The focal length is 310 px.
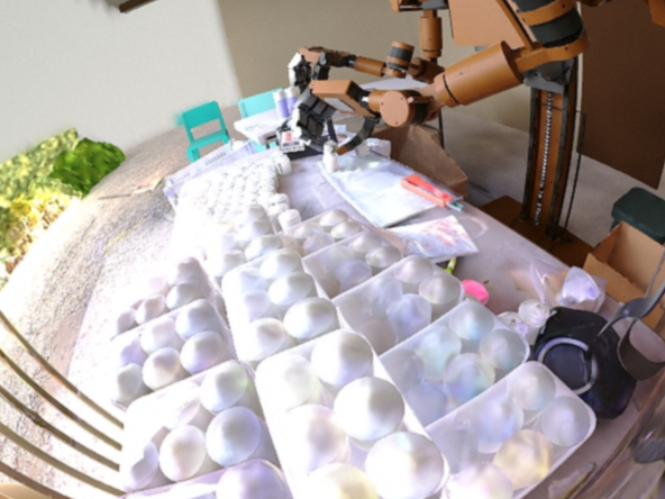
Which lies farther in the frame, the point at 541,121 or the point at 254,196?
the point at 541,121

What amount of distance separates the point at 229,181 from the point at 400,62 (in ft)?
1.903

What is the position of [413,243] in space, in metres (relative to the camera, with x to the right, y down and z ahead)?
(0.118, -0.009, 0.431)

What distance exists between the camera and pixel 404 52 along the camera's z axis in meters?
0.724

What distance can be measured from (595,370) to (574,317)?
0.225 ft

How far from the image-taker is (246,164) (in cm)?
84.5

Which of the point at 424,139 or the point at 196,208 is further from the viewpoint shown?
the point at 424,139

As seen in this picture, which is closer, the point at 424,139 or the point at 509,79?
the point at 509,79

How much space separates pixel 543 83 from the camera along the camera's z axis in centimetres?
62.1

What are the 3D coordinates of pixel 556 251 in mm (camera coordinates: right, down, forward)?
(789, 12, 874)

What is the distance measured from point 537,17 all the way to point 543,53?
0.059 m

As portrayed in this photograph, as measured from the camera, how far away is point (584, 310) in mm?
249

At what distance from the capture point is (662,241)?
635 millimetres

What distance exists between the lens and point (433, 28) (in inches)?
32.10

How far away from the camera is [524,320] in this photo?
0.262 meters

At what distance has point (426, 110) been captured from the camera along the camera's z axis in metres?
0.473

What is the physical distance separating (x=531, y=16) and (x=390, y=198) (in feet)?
1.338
